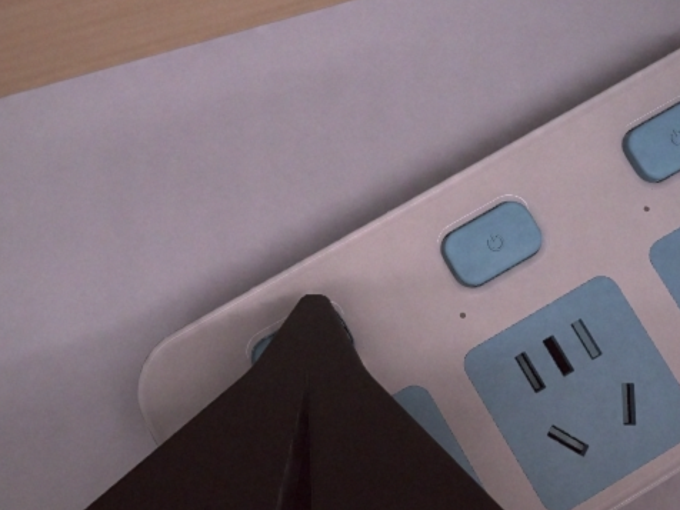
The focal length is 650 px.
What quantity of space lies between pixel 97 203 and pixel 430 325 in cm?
8.5

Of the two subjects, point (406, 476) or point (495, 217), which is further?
point (495, 217)

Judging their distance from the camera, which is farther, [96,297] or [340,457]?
[96,297]

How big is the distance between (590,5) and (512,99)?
0.105 ft

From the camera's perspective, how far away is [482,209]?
0.415 feet

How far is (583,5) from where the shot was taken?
0.536 feet

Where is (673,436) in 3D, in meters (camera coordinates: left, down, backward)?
(-0.062, 0.034, -0.121)

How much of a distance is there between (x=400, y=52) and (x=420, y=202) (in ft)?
0.174

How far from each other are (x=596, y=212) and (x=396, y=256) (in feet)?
0.131

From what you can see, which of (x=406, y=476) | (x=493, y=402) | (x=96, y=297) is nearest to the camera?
(x=406, y=476)

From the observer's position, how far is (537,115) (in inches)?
6.28

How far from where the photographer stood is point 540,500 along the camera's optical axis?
11.9cm

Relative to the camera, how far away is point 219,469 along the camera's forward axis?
0.061 metres

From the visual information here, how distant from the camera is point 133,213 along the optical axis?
15.5cm

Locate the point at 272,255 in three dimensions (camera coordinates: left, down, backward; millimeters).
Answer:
(16, 0, -154)

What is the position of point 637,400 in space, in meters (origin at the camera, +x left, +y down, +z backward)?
(-0.056, 0.027, -0.122)

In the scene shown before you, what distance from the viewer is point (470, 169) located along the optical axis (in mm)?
127

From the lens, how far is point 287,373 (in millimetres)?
82

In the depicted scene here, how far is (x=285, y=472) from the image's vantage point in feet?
0.202

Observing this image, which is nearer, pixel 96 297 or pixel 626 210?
pixel 626 210

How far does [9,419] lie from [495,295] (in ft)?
0.368

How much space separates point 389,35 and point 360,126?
2.5cm

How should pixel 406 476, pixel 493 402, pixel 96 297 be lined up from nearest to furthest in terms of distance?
pixel 406 476
pixel 493 402
pixel 96 297
